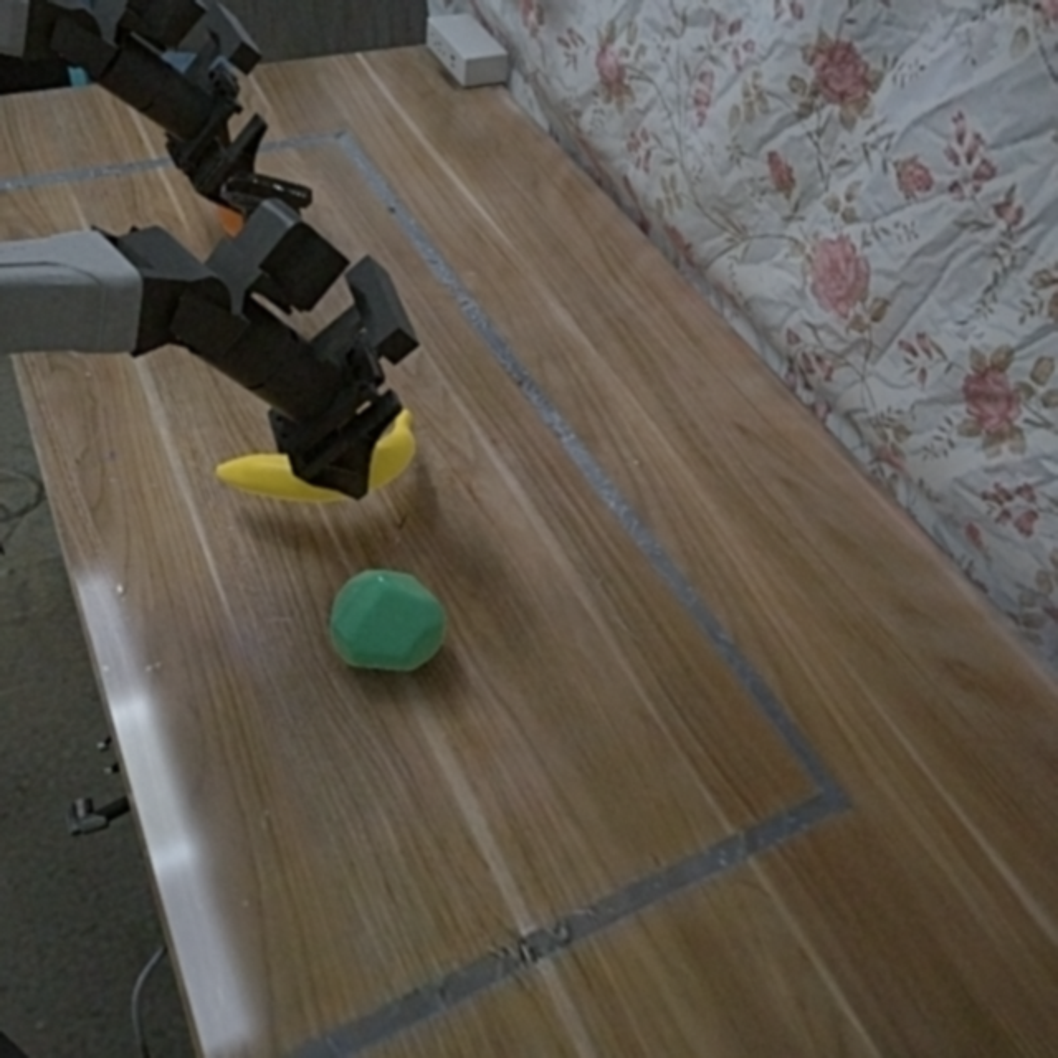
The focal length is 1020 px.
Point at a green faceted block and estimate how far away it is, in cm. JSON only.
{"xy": [395, 614], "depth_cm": 75.1}
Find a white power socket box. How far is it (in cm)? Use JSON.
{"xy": [490, 66], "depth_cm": 144.2}
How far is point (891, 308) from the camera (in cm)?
90.8
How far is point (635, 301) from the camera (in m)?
1.158
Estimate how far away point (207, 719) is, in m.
0.765
